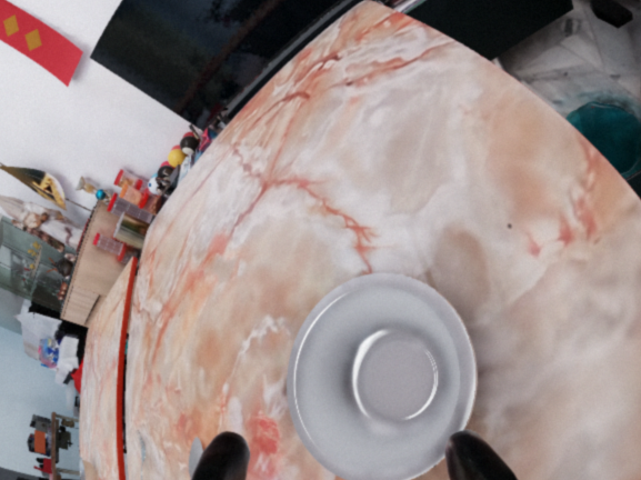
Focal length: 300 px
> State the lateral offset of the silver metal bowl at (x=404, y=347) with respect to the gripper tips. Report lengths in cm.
right 4.5 centimetres
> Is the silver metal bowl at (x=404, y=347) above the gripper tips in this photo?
yes
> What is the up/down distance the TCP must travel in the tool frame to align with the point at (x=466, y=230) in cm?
up 4.9 centimetres
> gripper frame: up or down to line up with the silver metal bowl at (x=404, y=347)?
down
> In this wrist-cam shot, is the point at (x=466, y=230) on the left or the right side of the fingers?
right
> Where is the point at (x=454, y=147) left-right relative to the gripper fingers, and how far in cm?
right 9.6 centimetres
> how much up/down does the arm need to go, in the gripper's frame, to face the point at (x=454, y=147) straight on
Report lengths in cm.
up 10.6 centimetres
